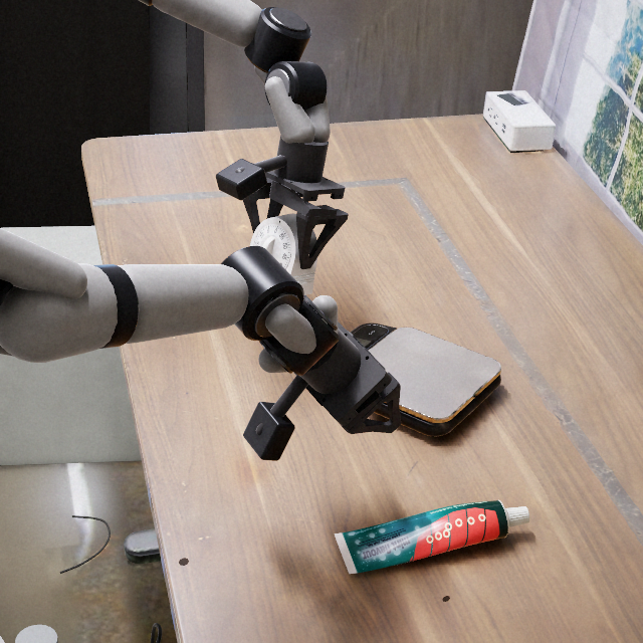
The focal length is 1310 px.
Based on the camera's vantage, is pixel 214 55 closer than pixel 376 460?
No

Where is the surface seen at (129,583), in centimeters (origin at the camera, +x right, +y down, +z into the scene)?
(-36.0, 48.9, 245.5)

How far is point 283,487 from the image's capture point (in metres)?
1.362

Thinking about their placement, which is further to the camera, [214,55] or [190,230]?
[214,55]

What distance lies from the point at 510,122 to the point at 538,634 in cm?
104.8

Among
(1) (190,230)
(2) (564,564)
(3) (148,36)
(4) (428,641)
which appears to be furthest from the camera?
(3) (148,36)

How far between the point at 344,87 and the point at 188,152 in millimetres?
1470

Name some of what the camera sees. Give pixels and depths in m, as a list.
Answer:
- white box [506, 113]: 2.082 m

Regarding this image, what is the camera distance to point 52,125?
3226mm

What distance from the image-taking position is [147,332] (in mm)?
1009

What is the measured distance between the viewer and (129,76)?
3.212 m

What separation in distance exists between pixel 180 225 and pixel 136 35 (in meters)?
1.464

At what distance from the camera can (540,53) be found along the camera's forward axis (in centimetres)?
219.5

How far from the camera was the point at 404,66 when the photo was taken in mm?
3443

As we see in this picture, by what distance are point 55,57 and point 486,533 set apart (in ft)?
7.179

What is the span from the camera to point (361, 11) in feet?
10.923

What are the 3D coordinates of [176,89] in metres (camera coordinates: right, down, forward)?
(-0.364, -0.581, 3.294)

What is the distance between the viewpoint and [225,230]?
5.976ft
